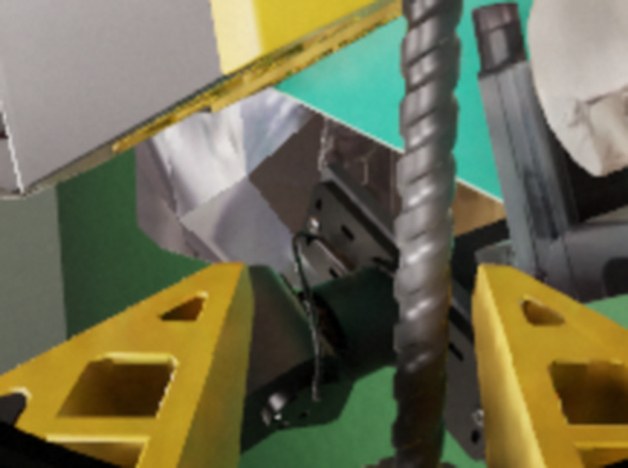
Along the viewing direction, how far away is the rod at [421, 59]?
Measured from the camera, the rod at [421, 59] is 97 mm away.

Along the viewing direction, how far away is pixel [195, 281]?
Measured from the camera, pixel [195, 281] is 109 mm away.

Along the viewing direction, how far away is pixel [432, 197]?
Measured from the camera, pixel [432, 197] is 104 mm away.

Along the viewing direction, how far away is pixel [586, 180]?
Measured from the camera, pixel [586, 180] is 313 mm away.

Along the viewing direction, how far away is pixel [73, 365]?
Measured from the camera, pixel [73, 365] is 96 mm away.

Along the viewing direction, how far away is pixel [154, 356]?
Measured from the camera, pixel [154, 356] is 97 mm away.

